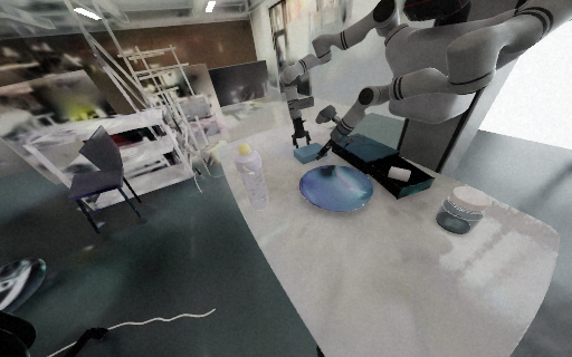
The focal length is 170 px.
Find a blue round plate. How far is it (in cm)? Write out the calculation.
Location: (345, 193)
Edges: (299, 188), (372, 188)
Apparent span = 372 - 299 = 73 px
Actual span ~ 25.2 cm
Depth = focal length * actual span / apparent span = 170 * 25.2 / 73 = 58.7 cm
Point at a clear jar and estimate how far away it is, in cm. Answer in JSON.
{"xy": [449, 220], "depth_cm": 44.2}
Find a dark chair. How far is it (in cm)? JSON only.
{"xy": [97, 182], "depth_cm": 152.3}
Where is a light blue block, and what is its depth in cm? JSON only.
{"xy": [311, 153], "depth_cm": 79.8}
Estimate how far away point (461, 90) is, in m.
0.372
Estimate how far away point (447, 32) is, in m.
0.474
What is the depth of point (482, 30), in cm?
31.7
